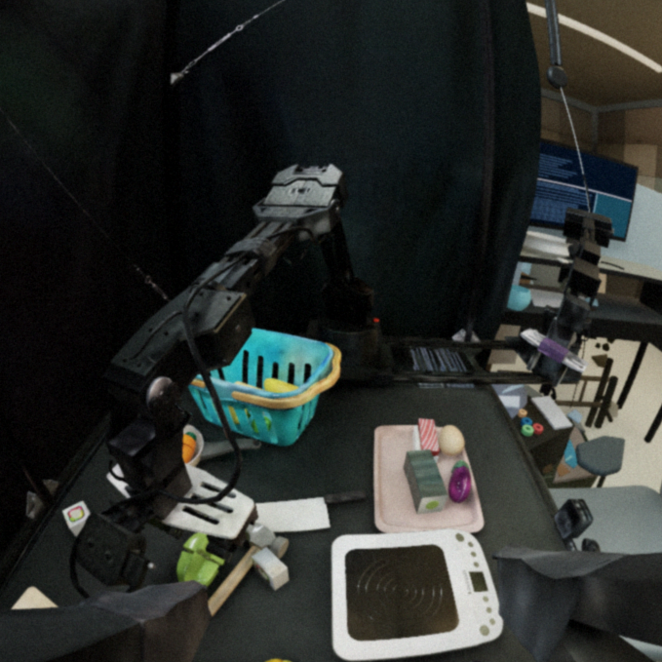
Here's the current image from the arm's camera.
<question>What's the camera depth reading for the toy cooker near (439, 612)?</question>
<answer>264 mm.</answer>
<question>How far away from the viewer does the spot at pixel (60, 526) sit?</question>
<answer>335 mm.</answer>
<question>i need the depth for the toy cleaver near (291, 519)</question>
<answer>409 mm.</answer>
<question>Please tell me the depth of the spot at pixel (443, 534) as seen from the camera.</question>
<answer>357 mm.</answer>
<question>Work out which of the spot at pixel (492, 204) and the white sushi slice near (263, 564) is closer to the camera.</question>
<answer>The white sushi slice near (263, 564).</answer>
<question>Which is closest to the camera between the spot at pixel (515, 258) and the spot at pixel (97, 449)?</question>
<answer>The spot at pixel (97, 449).</answer>
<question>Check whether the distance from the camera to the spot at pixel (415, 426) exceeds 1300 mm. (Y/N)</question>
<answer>N.</answer>
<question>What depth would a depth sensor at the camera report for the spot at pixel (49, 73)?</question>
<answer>297 mm.</answer>
